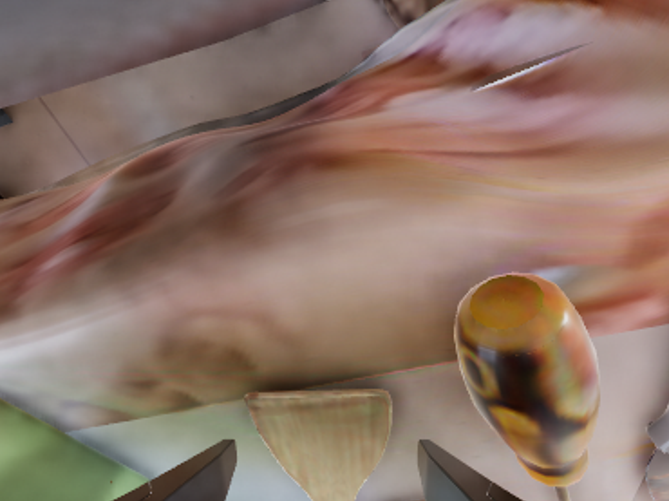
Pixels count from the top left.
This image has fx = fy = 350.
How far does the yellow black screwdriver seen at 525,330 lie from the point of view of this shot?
roughly 7.1 centimetres
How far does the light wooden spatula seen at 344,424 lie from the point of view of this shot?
roughly 12.9 centimetres
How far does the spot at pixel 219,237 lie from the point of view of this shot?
roughly 10.3 centimetres
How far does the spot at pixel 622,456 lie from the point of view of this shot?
roughly 15.2 centimetres
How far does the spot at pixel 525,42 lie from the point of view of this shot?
roughly 19.0 centimetres
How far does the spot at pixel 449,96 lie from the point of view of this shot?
roughly 18.6 centimetres
